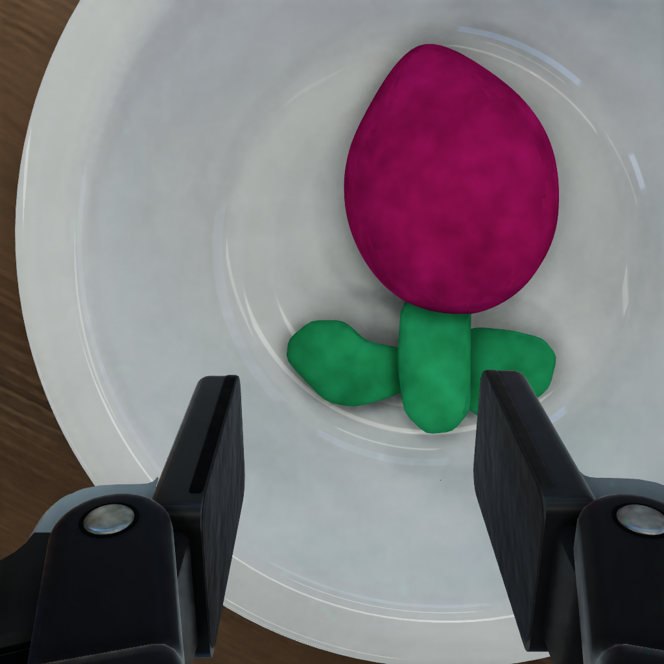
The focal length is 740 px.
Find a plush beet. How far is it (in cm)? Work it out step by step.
Position in the image: (462, 248)
Opposite edges: (404, 410), (507, 85)
Size in pixels = √((507 - 404)² + (410 - 85)²) = 341 px
Physical size ≈ 9.4 cm
Distance = focal length × physical size / size in pixels = 740 × 9.4 / 341 = 20.4 cm
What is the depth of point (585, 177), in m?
0.231
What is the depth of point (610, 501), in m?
0.076
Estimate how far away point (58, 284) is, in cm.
17.6
